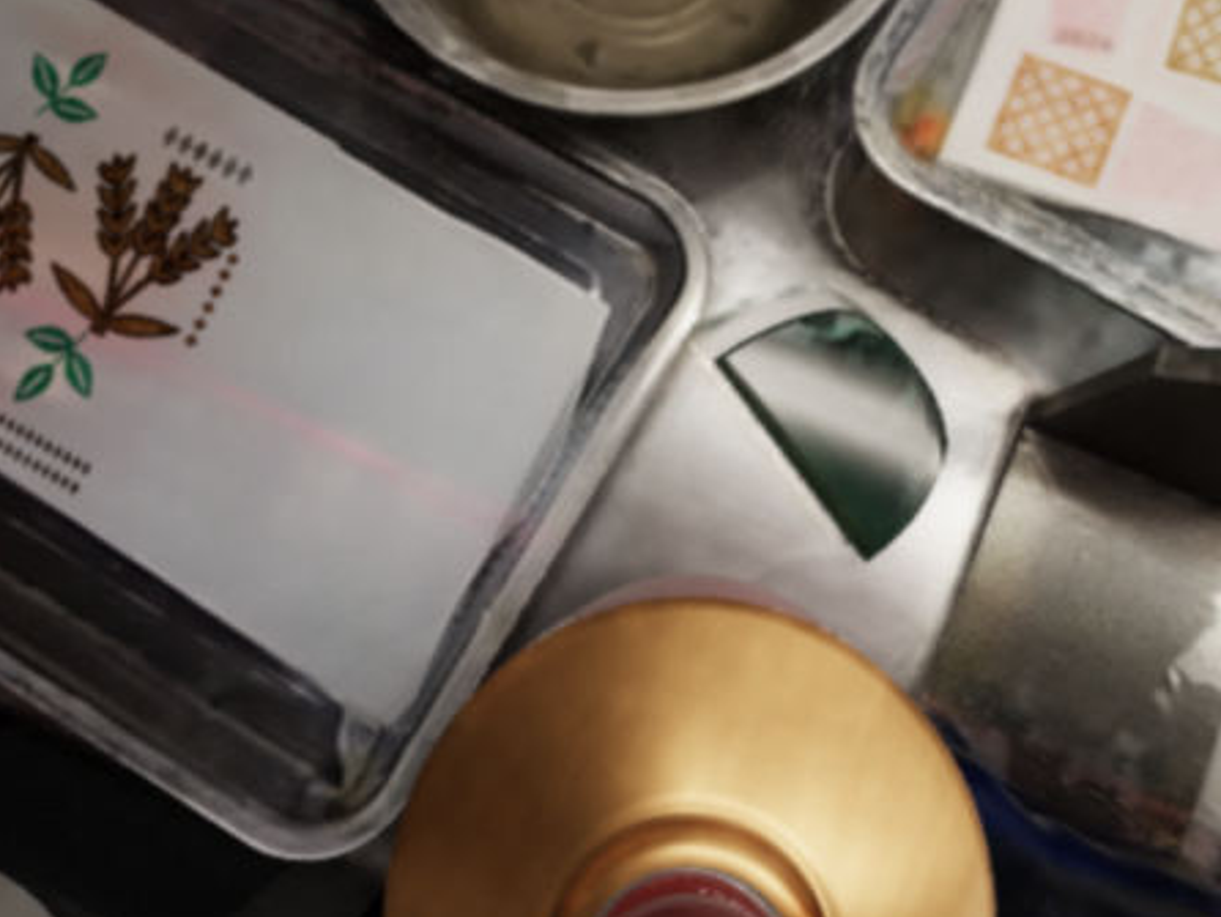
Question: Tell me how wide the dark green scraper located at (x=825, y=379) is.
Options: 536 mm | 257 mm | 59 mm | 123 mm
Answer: 59 mm

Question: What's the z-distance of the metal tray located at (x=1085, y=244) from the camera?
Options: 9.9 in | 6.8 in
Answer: 9.9 in

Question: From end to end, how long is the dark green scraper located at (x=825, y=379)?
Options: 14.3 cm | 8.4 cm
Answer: 8.4 cm

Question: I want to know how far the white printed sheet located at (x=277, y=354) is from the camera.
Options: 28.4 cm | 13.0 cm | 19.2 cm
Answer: 28.4 cm

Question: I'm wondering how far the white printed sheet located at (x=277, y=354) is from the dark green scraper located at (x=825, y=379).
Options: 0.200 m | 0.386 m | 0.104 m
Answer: 0.200 m

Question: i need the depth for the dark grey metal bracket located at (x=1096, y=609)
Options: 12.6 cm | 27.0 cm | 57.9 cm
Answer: 27.0 cm

